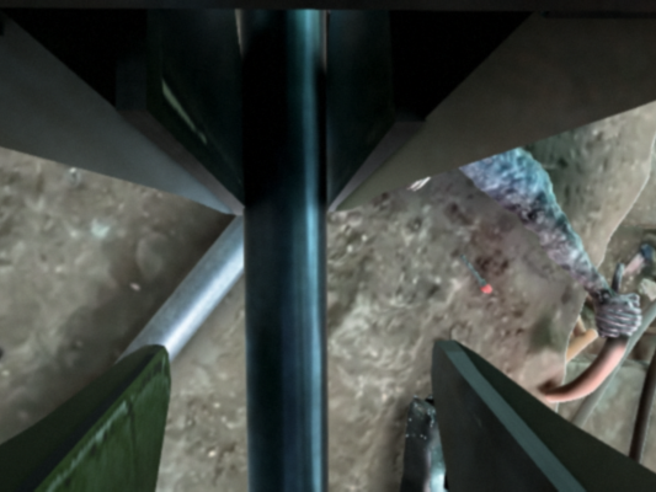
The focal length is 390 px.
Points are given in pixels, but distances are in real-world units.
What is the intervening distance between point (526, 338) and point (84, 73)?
0.289 m

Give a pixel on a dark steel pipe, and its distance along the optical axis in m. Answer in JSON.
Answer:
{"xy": [284, 188], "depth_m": 0.079}

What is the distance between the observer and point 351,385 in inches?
8.94

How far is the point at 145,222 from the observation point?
0.681 feet

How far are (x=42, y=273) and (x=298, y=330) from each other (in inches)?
7.16

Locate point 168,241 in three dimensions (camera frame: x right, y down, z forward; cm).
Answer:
(-8.7, -0.2, 21.0)

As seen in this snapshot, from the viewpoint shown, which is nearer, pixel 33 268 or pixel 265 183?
pixel 265 183

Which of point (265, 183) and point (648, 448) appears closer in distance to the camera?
point (265, 183)

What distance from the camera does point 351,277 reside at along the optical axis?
0.226 metres

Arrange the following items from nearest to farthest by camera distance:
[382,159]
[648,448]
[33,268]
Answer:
[382,159] → [33,268] → [648,448]

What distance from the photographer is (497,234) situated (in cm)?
24.6

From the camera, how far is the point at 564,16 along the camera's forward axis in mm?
22

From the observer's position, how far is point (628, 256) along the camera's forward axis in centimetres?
50.5

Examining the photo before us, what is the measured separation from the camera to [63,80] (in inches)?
1.10

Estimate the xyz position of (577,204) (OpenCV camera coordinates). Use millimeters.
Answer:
(163, -27, 267)

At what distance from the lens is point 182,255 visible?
0.701 feet

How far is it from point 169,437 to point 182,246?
103 mm

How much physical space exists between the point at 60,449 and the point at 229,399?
180mm

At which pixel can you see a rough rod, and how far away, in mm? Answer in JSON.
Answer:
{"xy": [500, 171], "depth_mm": 209}
